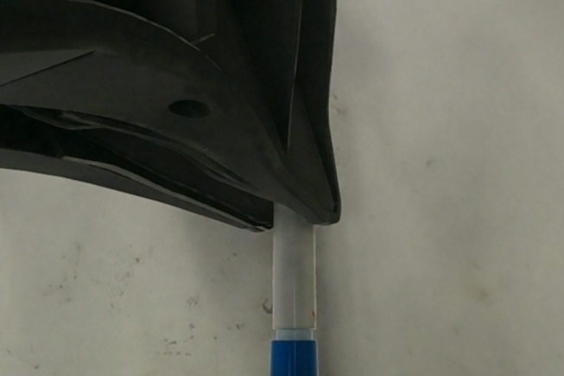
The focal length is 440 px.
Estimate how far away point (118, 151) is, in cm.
9.2
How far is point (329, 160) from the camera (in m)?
0.13
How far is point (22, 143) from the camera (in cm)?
7.8
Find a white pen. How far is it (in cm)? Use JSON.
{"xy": [297, 324], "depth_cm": 12.7}
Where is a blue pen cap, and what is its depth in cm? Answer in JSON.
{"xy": [298, 358], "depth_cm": 12.4}
